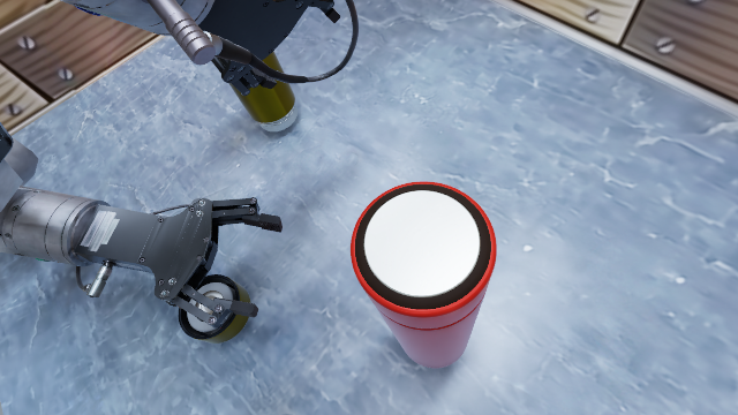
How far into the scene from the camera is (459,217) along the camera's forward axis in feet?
0.56

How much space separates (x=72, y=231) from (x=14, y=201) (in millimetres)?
52

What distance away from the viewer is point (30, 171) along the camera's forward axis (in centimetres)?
34.1

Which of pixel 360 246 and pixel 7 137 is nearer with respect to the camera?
pixel 360 246

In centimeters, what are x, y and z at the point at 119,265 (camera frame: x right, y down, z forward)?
(-20.8, 4.9, 31.6)

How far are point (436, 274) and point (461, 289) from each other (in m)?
0.01

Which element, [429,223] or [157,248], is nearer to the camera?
[429,223]

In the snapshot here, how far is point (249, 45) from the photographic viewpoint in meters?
0.25

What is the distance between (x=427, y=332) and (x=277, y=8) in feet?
0.70

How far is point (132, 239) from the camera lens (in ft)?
1.01

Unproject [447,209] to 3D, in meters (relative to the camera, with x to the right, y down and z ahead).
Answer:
(0.036, 0.001, 0.172)

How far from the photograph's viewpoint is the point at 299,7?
25.5 centimetres

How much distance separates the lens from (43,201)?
30.0 centimetres

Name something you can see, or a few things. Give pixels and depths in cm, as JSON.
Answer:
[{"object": "red thermos lid", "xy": [435, 248], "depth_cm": 16.4}]

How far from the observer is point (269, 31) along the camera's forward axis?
0.25 metres

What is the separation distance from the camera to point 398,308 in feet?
0.52

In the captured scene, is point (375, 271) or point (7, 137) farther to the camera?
point (7, 137)

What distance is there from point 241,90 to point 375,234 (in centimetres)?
19.8
